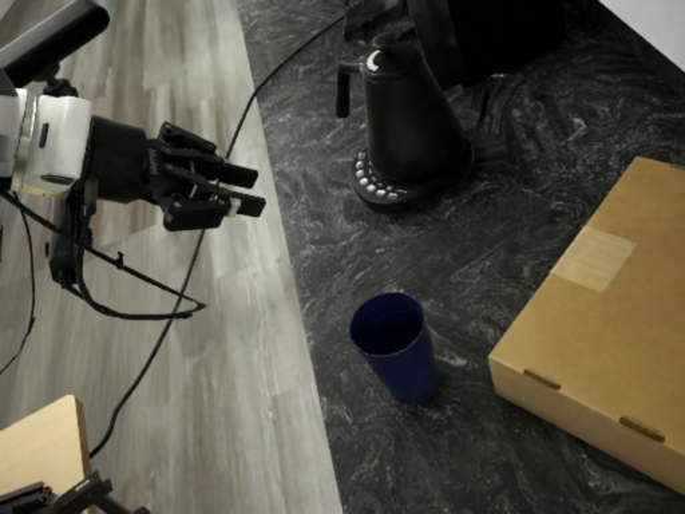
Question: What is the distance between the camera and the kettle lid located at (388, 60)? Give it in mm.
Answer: 841 mm

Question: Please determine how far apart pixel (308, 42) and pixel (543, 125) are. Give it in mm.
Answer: 588 mm

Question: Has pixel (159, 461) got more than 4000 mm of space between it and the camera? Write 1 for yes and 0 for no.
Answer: 0

